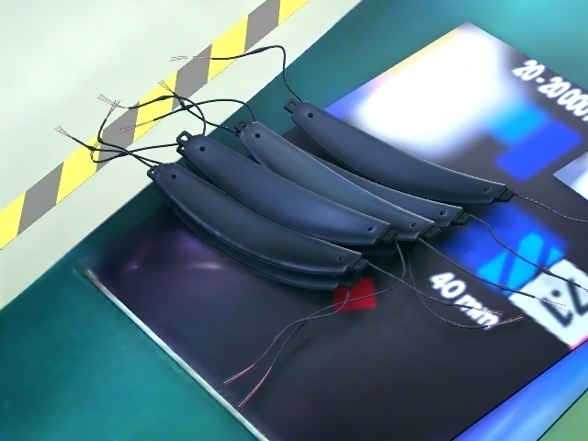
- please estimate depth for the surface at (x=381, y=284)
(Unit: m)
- about 1.8 m
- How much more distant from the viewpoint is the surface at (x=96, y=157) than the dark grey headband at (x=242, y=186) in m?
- about 1.3 m
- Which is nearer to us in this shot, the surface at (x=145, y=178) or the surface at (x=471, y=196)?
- the surface at (x=471, y=196)
